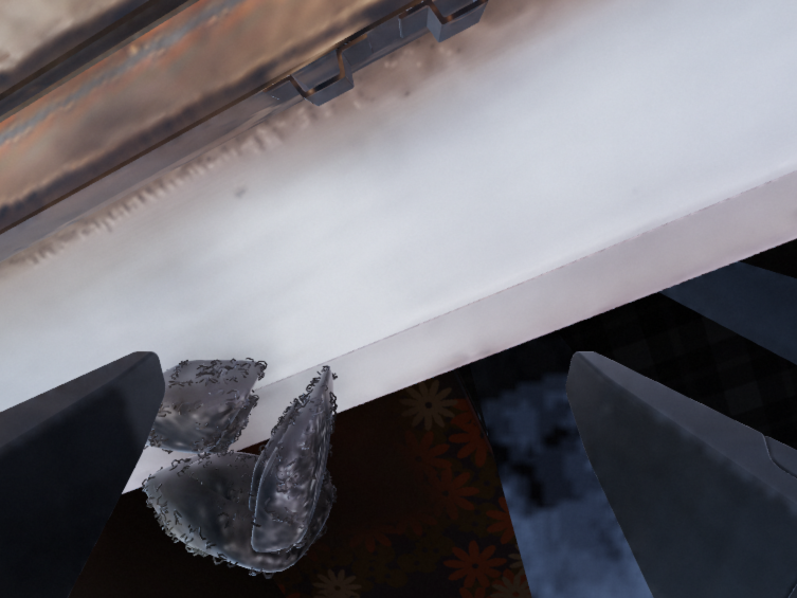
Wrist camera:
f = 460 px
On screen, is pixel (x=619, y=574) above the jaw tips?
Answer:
No.
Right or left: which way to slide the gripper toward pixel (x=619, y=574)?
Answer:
Confirmed: right.
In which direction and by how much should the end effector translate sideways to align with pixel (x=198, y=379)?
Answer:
About 6.2 cm to the left, I think.
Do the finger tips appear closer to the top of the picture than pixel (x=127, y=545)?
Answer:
Yes.
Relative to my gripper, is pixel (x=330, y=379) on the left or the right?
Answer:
Should be left.
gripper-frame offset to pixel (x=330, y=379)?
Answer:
Move 1.6 cm to the left, 4.6 cm down and 6.3 cm forward.
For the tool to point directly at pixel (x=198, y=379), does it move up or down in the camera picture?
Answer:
Go down to aim at pixel (x=198, y=379).
